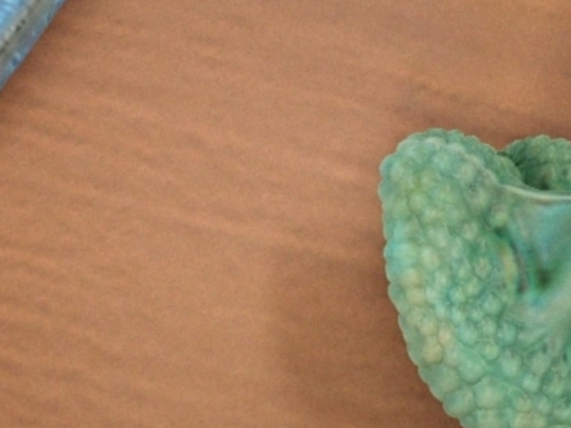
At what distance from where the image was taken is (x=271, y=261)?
484 mm

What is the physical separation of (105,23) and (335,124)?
0.119 ft

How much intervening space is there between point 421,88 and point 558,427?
63 mm

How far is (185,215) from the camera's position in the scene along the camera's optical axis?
482mm

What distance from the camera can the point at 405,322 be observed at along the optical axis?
463 millimetres

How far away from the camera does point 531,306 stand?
459 millimetres

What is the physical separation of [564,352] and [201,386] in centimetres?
5.2

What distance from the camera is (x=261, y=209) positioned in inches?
19.13

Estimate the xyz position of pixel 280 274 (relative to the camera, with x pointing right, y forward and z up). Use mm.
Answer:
(-1, 484, -9)

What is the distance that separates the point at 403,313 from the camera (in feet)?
1.514

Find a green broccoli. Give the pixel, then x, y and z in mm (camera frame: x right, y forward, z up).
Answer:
(522, 316), at (32, 458, -14)

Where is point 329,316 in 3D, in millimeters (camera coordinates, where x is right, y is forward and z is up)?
(6, 484, -15)

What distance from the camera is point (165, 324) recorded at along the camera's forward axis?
476 mm

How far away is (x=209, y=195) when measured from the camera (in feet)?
1.588

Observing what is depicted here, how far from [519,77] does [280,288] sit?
5.2 cm
